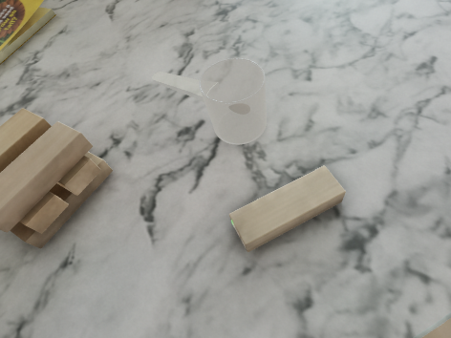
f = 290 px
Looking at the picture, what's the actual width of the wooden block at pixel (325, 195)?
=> roughly 2.7 cm
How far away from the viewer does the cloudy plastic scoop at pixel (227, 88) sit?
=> That's 24.0 cm.
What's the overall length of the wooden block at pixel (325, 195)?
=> It's 7.5 cm long.
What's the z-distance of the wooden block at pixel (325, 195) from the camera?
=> Maybe 19.1 cm.
